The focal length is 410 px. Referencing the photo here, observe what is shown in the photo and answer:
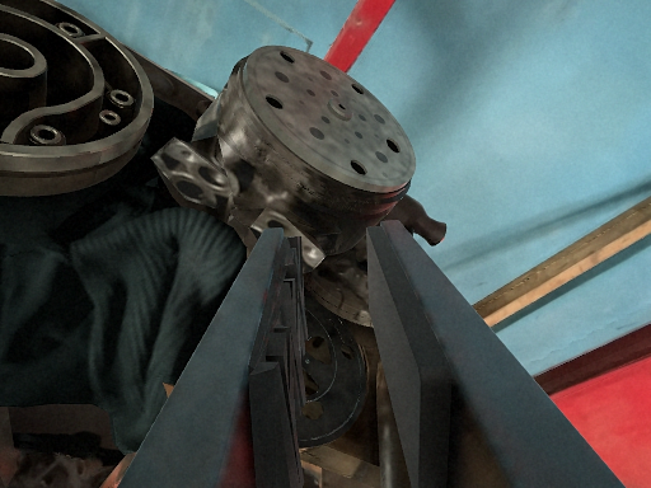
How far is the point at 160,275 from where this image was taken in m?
0.18

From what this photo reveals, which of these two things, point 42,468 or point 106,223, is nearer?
point 106,223

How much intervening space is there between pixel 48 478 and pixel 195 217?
649mm

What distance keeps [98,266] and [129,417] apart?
92mm

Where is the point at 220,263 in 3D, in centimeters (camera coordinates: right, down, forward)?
(-5.2, 1.0, 20.3)

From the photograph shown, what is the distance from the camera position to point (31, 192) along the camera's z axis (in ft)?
0.56

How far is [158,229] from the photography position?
0.19m

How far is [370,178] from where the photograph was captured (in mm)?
211

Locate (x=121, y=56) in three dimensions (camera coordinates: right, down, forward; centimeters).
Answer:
(-11.0, -10.1, 22.2)

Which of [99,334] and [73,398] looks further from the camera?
[73,398]

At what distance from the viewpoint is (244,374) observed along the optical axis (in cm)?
4.0

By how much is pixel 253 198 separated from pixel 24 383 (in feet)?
0.46

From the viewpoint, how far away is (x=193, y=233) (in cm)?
19.6

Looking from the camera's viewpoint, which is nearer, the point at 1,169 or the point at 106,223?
the point at 1,169

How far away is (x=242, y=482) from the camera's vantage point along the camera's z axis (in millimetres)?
36

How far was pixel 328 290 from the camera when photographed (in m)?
0.26

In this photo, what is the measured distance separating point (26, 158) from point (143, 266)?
0.195 feet
